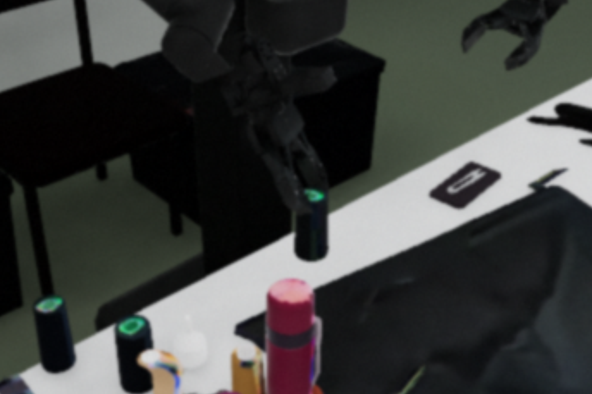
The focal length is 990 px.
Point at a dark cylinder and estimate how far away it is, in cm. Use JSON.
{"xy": [310, 243], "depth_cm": 154.7}
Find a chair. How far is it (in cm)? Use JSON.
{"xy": [73, 110], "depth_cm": 281.2}
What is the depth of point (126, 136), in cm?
269.6
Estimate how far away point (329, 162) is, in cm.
325.1
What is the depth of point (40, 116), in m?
2.78
